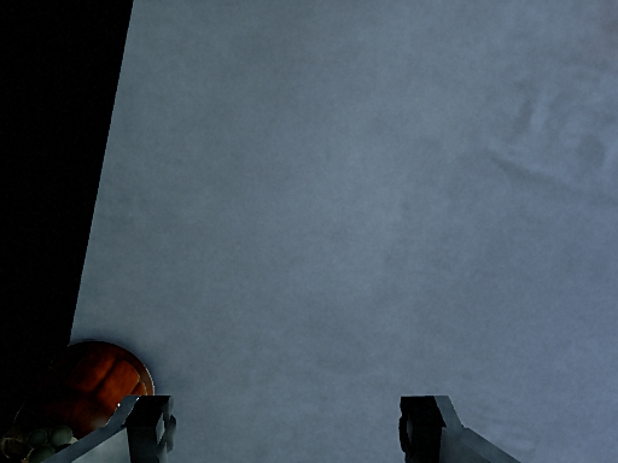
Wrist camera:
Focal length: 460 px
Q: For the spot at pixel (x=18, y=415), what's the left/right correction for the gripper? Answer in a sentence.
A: Compared with the fingertips, the spot at pixel (x=18, y=415) sits off to the side by 0.131 metres to the left.
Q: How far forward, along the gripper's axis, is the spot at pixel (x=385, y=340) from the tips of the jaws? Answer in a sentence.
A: The approach depth from the fingertips to the spot at pixel (x=385, y=340) is about 0.102 metres.
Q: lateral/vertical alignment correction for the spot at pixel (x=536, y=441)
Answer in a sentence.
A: Aiming the tool tip at the spot at pixel (x=536, y=441) without moving forward requires 0.143 metres to the right and 0.099 metres down.
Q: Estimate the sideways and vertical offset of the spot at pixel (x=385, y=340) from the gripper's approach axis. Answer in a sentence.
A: The gripper should go 0.050 metres to the right and 0.031 metres down.
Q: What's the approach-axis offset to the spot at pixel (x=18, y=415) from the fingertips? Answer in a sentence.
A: Measured along the approach axis, the fingertips are short of the spot at pixel (x=18, y=415) by 0.059 metres.
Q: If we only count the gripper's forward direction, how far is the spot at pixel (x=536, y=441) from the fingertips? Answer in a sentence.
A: In the gripper's forward direction, the gap from the tips to the spot at pixel (x=536, y=441) measures 0.102 metres.
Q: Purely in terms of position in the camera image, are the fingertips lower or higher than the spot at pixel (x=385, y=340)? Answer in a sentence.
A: The fingertips are lower in the camera image.
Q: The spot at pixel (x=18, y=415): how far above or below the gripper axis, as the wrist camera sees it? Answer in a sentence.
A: In the tool frame, the up-or-down offset from the tool line to the spot at pixel (x=18, y=415) is 0.047 metres down.
